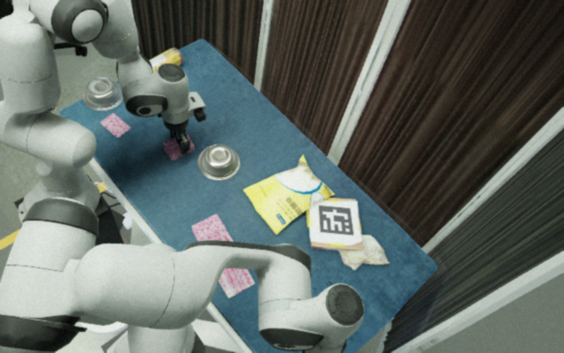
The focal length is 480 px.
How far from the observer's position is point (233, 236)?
4.750 feet

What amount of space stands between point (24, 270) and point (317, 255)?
0.94 m

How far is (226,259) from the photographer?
76.6 centimetres

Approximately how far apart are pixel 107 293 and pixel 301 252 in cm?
36.5

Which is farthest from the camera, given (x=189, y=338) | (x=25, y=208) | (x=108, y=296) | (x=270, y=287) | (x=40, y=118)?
(x=25, y=208)

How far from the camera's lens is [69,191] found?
128.3 centimetres

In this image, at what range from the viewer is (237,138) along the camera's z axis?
162.6 centimetres

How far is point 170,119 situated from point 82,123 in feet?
1.23

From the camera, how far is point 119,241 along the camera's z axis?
165.1cm

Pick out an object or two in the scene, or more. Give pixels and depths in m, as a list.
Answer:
- yellow snack bag (276, 210): 1.482 m
- silver metal bowl (102, 91): 1.598 m
- pink playing card (115, 122): 1.592 m
- crumpled off-white packet (370, 243): 1.467 m

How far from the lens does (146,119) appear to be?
1615mm

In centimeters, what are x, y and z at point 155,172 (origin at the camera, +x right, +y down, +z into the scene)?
(-39.8, -1.2, 152.0)

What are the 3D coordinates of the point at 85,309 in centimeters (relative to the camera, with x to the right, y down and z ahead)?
(-25.6, 17.3, 63.0)

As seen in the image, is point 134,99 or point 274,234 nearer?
point 134,99

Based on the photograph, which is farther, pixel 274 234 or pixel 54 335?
pixel 274 234

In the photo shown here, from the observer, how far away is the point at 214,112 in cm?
166.7

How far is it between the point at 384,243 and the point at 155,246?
775 mm

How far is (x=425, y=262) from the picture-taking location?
58.58 inches
